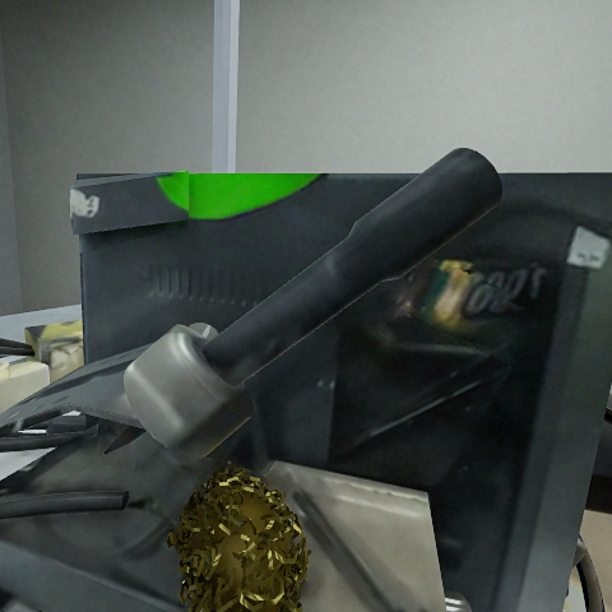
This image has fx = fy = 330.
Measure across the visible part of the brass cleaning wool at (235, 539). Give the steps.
Physical span: about 3.9 cm
Edges: (167, 539), (307, 539)
Span in pixels = 307 - 167 = 140 px
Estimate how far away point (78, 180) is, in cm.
15.7
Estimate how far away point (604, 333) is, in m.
0.12
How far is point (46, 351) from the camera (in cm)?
31.0
